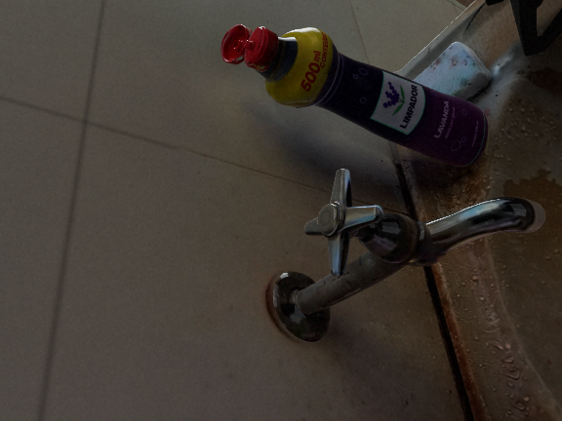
between the spot at pixel column 33, row 133 and the silver tap handle at column 340, row 233 which is further from camera
The spot at pixel column 33, row 133, by depth.
the depth at the purple cleaner bottle at column 389, row 103?
Its depth is about 36.6 centimeters.
What's the camera depth reading for the spot at pixel column 133, row 176?
27.9 centimeters, roughly.
Give me the range from the camera to the spot at pixel column 18, row 71.
Depth: 26.8 centimeters.
Say how far the purple cleaner bottle at column 389, row 103 is from the silver tap handle at column 340, row 233.
~20.1 centimeters
